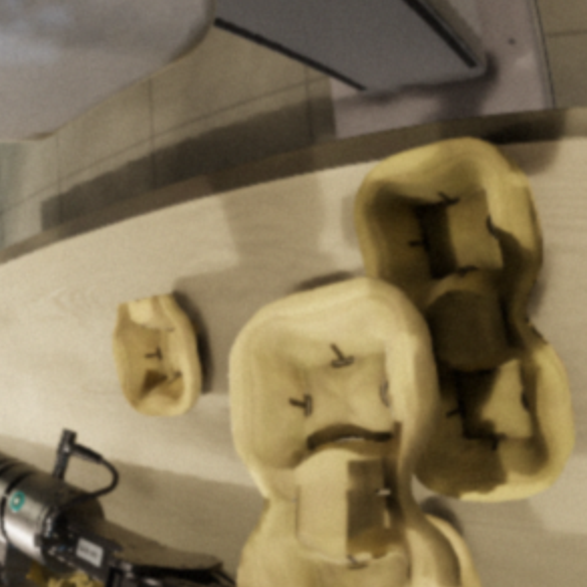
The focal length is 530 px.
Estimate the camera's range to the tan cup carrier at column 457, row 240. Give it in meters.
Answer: Around 0.324 meters.
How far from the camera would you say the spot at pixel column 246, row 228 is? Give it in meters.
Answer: Around 0.452 meters.
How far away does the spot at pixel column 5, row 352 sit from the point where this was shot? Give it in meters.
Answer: Around 0.759 meters.
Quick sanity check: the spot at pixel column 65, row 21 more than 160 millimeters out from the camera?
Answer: Yes.
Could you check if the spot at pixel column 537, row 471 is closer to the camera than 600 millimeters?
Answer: Yes.
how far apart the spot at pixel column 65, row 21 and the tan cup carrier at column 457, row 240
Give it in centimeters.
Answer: Around 25.6 centimeters.
